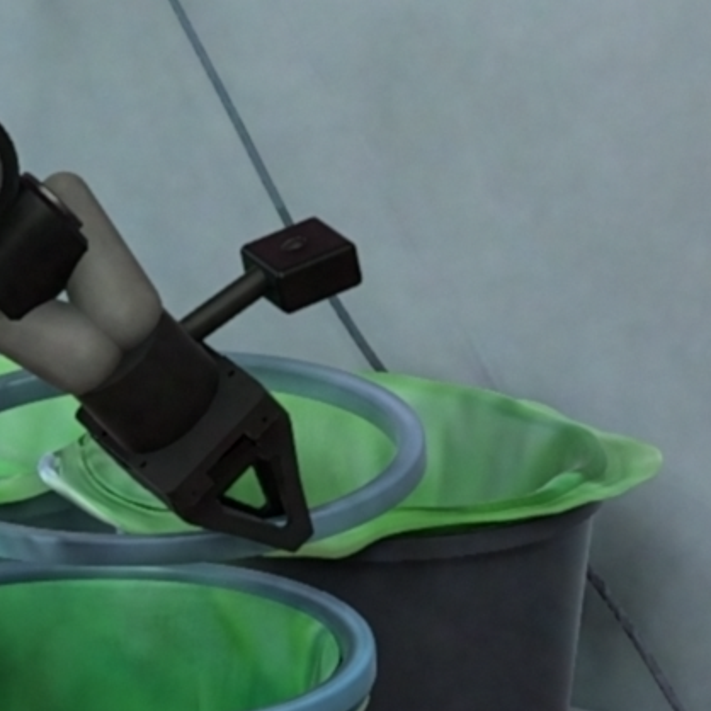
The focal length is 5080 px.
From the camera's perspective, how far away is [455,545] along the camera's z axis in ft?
8.243

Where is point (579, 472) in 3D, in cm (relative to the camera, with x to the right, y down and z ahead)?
(11.4, 5.9, 258.1)

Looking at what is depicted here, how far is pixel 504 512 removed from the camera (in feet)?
8.270

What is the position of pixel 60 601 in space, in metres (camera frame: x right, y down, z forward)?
(-0.143, 0.119, 2.463)

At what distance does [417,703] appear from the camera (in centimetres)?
254.2

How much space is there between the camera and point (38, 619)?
2.462m

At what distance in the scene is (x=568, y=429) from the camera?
2.665 metres

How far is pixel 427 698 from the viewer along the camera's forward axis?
2542 millimetres

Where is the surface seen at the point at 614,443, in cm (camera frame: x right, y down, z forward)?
(13.6, 4.6, 266.4)

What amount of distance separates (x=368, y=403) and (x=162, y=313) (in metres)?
0.261

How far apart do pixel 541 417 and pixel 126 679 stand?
328 mm

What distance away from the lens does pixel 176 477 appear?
2.251 m

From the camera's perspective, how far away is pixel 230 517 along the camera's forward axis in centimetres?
229.8

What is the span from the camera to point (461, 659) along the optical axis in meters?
2.543
